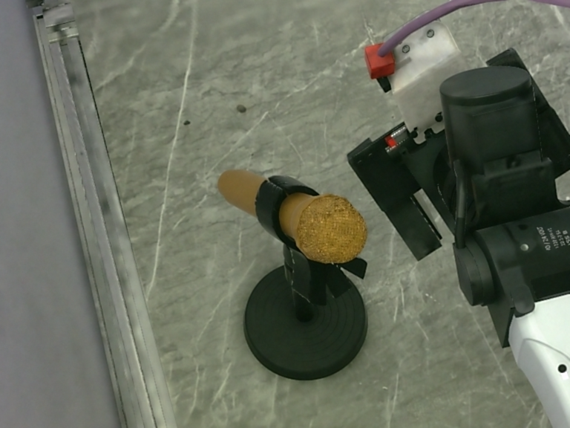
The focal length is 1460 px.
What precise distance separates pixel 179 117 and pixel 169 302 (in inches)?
7.61

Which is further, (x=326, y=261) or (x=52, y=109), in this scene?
(x=52, y=109)

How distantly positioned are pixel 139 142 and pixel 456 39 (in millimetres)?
327

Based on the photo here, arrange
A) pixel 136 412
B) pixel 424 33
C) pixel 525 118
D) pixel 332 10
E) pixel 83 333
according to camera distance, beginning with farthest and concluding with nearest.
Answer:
pixel 332 10 > pixel 136 412 > pixel 83 333 > pixel 424 33 > pixel 525 118

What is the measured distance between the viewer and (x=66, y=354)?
1089 millimetres

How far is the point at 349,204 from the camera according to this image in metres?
1.03

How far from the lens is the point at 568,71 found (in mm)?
1414

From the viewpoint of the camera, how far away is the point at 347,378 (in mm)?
1288

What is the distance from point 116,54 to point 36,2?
116 millimetres

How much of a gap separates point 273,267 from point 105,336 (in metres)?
0.17

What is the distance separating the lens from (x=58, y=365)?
1.02m

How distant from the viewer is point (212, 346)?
1.31 m

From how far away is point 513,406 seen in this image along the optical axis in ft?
4.17

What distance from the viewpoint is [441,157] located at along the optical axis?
1.00 meters

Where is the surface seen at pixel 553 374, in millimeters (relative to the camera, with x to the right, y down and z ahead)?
(150, 89, 816)

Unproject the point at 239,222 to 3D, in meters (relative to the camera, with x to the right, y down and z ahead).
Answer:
(-0.043, 0.008, 1.359)

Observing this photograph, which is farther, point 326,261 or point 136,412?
point 136,412
